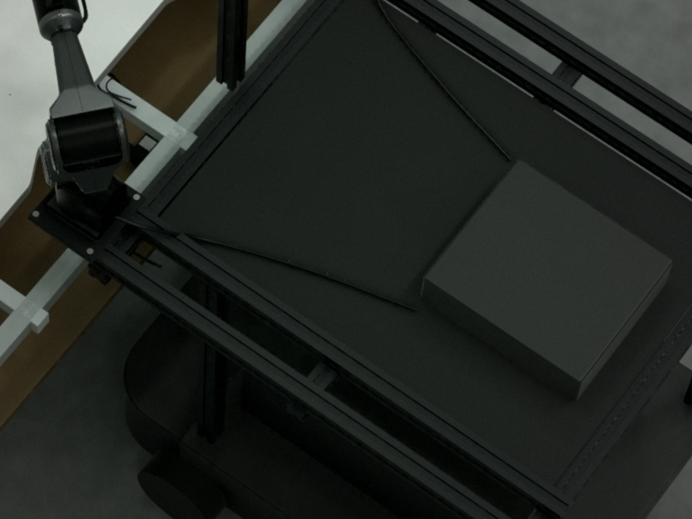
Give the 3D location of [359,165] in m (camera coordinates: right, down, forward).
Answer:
(0.019, -0.132, 4.572)

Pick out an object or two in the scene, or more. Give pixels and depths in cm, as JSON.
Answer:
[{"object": "black wires", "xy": [191, 237], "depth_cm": 449.3}]

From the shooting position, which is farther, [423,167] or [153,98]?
[153,98]

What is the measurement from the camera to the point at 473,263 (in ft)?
14.56

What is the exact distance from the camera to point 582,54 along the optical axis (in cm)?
464.5

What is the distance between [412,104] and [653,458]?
30.39 inches

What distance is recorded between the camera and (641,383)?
4454 millimetres

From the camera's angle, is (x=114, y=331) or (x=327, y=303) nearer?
(x=327, y=303)

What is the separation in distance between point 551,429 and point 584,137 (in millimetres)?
452

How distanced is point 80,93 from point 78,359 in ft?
4.32

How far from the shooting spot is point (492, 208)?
176.15 inches

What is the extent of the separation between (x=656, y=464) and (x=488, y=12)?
0.80m

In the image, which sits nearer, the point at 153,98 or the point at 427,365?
the point at 427,365

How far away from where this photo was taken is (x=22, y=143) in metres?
4.66

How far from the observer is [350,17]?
467.4cm

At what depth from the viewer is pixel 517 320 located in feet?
14.45

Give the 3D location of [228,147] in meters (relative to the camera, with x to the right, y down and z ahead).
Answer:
(-0.165, -0.157, 4.574)

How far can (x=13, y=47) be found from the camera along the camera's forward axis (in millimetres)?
4723
